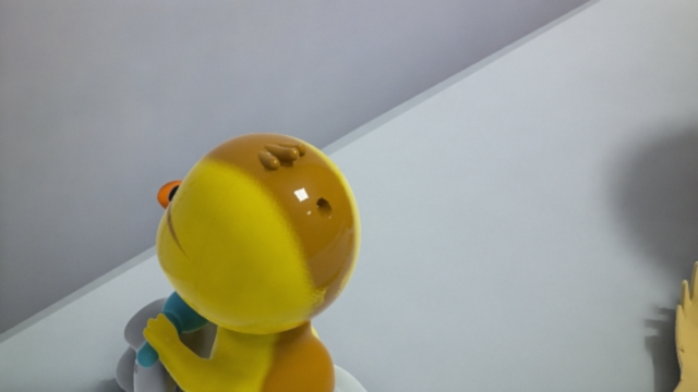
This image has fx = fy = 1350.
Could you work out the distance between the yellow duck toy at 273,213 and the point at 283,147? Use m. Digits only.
0.019

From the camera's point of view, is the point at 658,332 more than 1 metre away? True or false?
false

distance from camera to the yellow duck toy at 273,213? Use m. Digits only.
0.342

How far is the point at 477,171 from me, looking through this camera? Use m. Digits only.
0.562

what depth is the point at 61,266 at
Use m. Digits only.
0.477

